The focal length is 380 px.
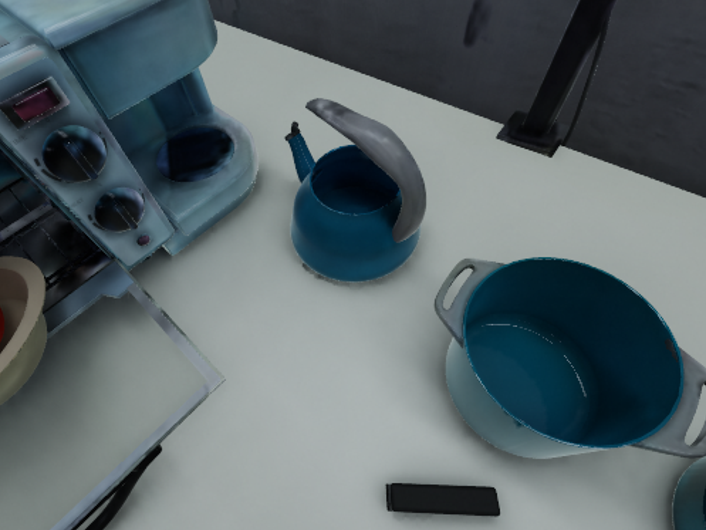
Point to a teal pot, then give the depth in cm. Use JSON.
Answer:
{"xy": [585, 361], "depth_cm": 30.1}

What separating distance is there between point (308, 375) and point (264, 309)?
0.072 meters

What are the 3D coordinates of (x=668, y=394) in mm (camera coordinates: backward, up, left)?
(-222, -70, -166)

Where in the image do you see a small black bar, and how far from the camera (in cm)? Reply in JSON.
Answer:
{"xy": [433, 495], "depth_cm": 24.0}

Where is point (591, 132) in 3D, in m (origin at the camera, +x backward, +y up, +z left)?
(-0.663, 0.214, -0.379)

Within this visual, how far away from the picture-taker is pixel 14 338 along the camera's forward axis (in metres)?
0.210

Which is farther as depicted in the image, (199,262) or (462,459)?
(199,262)

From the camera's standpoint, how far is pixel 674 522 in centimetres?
25.1

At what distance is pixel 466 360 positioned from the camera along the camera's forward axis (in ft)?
0.754

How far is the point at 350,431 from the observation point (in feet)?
0.912

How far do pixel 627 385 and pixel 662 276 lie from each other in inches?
5.62

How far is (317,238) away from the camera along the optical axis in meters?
0.311

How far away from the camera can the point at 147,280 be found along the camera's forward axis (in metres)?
0.342

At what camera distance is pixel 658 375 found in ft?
0.775

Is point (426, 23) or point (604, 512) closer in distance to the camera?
point (604, 512)

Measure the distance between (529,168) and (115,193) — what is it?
1.287 feet

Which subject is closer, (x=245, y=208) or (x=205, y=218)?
(x=205, y=218)

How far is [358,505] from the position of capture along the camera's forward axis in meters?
0.254

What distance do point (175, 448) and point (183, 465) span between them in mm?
14

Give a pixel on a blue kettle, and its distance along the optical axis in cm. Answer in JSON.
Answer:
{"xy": [343, 233], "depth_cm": 30.1}
